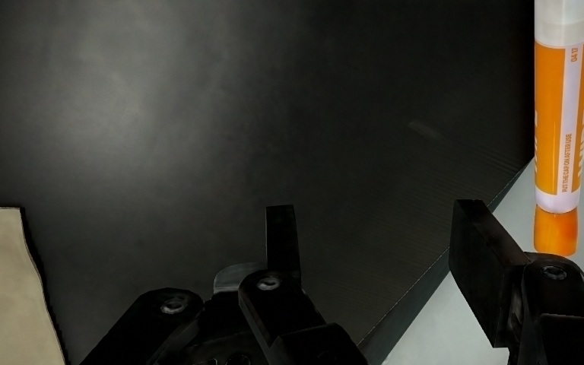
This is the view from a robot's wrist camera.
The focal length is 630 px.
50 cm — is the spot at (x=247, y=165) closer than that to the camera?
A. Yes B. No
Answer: A. Yes
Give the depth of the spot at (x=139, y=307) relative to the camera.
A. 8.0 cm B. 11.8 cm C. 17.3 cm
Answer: B. 11.8 cm
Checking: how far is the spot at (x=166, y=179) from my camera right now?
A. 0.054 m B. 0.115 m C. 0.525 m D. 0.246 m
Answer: D. 0.246 m
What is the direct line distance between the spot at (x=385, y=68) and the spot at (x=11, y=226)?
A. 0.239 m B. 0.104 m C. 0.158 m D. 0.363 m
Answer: C. 0.158 m
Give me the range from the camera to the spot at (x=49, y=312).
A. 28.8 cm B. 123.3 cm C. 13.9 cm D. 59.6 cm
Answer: A. 28.8 cm
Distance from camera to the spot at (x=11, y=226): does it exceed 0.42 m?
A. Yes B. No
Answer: B. No
